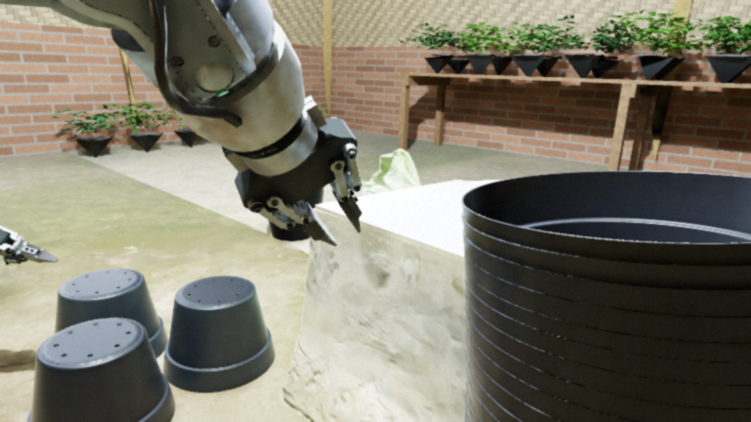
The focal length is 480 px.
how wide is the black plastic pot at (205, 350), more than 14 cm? yes
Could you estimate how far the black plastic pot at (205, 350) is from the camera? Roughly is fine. about 90 cm
